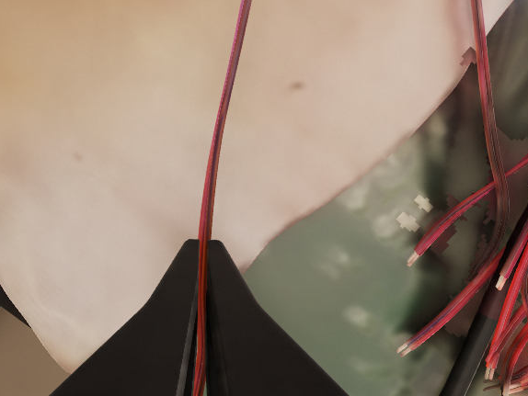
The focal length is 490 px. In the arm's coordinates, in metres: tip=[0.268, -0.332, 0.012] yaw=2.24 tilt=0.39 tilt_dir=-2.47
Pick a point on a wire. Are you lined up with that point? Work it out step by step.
Wire: at (526, 288)
Spot straight below the gripper: (203, 218)
Gap right in the picture ≈ 0.102 m
Gap up in the picture ≈ -0.018 m
Picture right, in the arm's axes = (cos(yaw), sin(yaw)) = (cos(2.24), sin(2.24)) = (-0.620, 0.784)
Picture up, in the arm's axes = (-sin(yaw), cos(yaw)) = (-0.784, -0.620)
Move = gap right × picture right + gap up × picture up = 0.102 × (-0.620, 0.784) + (-0.018) × (-0.784, -0.620) = (-0.049, 0.091) m
New position = tip + move = (0.268, -0.332) + (-0.049, 0.091) = (0.219, -0.241) m
Length of the move = √((-0.049)² + 0.091²) = 0.103 m
Lined up (within 0.02 m)? 0.103 ≥ 0.02, so no
